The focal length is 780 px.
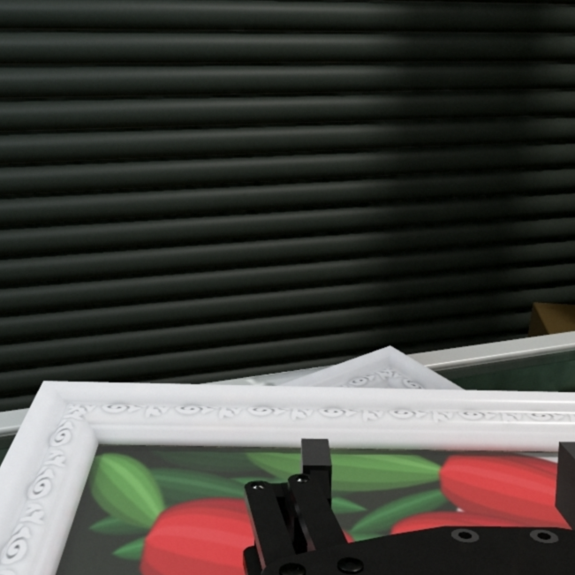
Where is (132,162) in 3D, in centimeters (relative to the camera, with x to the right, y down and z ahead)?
(-38.2, -30.8, 192.3)

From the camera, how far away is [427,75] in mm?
2017

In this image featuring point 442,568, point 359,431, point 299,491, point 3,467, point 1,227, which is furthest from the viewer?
point 1,227

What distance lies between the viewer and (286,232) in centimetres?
210.3

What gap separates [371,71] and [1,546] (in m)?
1.852

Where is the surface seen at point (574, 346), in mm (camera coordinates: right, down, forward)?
(191, 39, 517)

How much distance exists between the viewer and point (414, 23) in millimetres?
1949

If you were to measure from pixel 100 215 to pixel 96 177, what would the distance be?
0.329ft

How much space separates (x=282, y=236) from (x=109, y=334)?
0.530 metres

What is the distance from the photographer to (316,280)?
7.178 feet

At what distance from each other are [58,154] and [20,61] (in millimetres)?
227

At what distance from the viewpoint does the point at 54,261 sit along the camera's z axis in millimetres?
1963

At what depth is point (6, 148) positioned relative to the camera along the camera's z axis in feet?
5.939

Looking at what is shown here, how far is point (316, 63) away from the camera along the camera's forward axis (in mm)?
1955

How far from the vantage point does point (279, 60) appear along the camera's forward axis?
1904 mm

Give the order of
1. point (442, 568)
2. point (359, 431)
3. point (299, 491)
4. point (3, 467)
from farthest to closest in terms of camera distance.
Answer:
1. point (359, 431)
2. point (3, 467)
3. point (299, 491)
4. point (442, 568)

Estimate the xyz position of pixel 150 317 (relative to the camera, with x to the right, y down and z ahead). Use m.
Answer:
(-0.362, 0.078, 2.090)

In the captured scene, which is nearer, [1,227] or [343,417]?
[343,417]

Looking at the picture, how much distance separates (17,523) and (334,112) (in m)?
1.807

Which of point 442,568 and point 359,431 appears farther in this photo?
point 359,431

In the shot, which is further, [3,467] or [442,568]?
[3,467]

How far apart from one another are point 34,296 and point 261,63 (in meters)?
0.817

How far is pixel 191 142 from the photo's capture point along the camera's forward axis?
1921 mm
